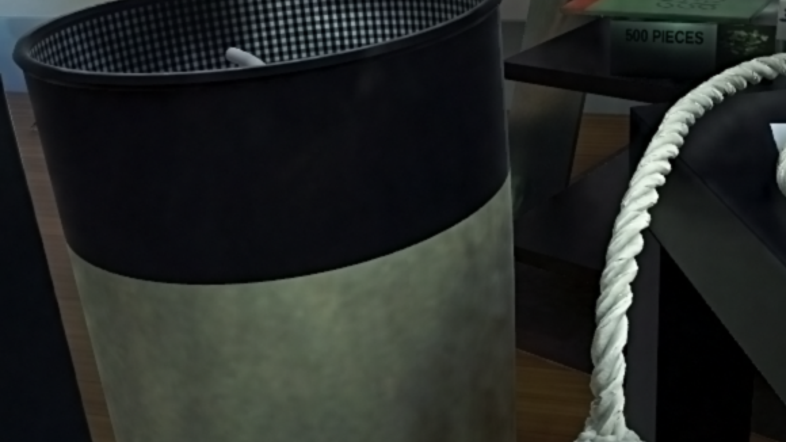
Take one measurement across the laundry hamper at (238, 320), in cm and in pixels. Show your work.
True size: about 29.3 cm
Opposite edges: (86, 326), (514, 311)
Size in the image = sqrt((514 - 86)^2 + (326 - 311)^2) = 428 px
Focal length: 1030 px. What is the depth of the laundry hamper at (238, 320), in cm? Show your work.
Depth = focal length * true size / size in the image = 1030 * 29.3 / 428 = 70.5 cm
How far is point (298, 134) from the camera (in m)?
0.578
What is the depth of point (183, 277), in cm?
61.8
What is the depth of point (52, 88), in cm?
60.4
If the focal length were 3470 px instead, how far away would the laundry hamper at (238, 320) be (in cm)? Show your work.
Depth = focal length * true size / size in the image = 3470 * 29.3 / 428 = 237.5 cm
